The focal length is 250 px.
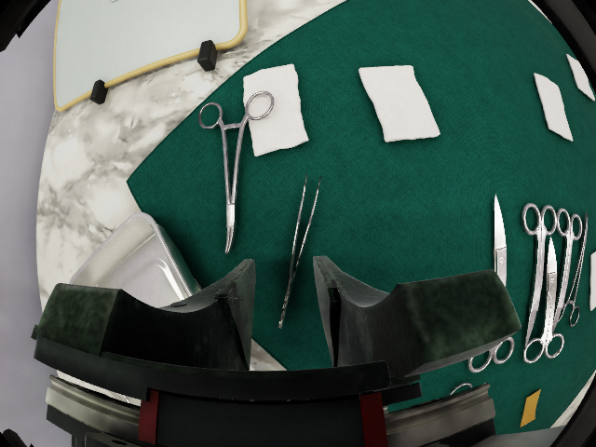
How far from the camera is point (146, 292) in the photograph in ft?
0.630

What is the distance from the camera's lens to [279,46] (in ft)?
0.612

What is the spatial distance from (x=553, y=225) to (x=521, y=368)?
0.486 feet

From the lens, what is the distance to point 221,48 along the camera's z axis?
189 mm

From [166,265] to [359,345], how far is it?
0.184 m

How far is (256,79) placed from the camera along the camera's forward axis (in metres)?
0.184

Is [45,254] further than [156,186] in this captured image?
Yes

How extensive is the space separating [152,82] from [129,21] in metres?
0.094

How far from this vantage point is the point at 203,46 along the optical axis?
0.579 feet

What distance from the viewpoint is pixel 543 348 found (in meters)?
0.138

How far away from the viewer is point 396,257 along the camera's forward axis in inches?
6.80

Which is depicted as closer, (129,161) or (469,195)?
(469,195)

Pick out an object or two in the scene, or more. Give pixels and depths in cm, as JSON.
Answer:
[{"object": "silver hemostat", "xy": [570, 302], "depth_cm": 14.3}, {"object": "white gauze", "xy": [413, 118], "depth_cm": 16.8}, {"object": "silver tweezers", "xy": [287, 293], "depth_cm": 16.9}, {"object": "silver clamp", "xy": [231, 206], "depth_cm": 17.8}]

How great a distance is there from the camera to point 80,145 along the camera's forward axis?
0.700ft

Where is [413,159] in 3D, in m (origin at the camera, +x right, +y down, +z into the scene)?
(0.088, -0.049, 0.174)

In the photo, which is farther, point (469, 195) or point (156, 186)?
point (156, 186)

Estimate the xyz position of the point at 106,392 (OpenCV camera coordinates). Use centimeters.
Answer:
(-24.4, 21.6, 20.1)
